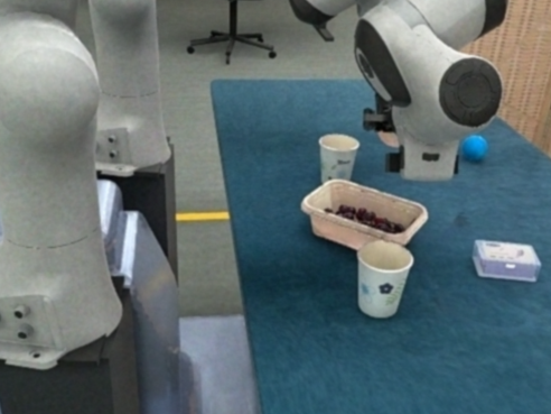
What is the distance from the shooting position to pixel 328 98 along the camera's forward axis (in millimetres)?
1618

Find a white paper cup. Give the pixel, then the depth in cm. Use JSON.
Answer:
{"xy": [386, 290], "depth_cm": 82.6}

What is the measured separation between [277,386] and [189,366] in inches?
25.96

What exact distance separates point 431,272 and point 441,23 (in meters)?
0.41

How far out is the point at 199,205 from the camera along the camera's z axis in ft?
8.62

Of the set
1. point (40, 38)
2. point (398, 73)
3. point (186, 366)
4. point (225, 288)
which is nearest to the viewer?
point (40, 38)

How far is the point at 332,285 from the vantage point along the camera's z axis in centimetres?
91.6

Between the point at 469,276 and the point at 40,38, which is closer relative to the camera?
the point at 40,38

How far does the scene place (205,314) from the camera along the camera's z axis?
79.61 inches

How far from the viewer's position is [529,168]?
1.29 meters

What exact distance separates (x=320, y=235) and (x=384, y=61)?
15.97 inches

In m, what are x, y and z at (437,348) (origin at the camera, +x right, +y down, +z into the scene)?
(0.205, 0.179, 0.808)

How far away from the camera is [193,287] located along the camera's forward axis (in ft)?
7.03

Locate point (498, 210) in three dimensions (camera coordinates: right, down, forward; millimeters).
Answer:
(400, 6, 1134)

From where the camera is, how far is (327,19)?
43.48 inches

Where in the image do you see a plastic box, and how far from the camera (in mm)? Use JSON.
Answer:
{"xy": [513, 267], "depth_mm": 933}

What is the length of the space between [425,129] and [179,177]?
2.22m

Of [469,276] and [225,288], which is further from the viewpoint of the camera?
[225,288]

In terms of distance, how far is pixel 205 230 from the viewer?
2.46 meters
